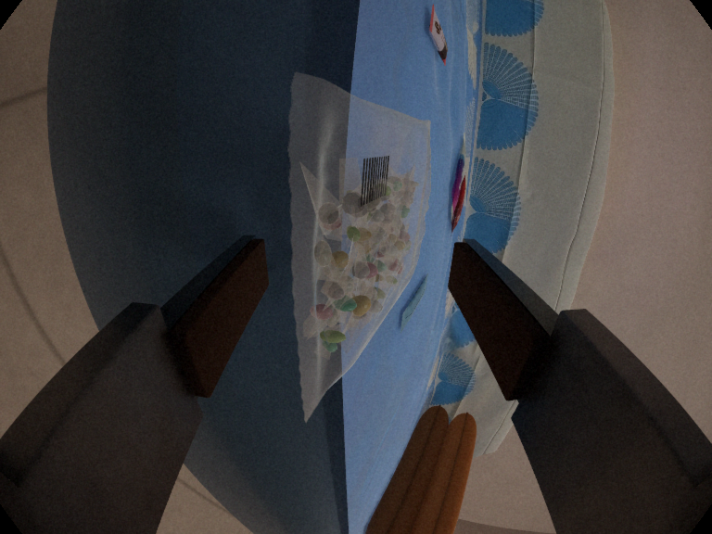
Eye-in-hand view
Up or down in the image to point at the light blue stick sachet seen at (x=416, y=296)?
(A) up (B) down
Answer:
(B)
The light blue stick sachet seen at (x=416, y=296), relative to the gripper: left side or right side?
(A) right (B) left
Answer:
(A)
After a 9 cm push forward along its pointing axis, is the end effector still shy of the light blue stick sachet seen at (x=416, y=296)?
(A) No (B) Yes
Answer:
(B)
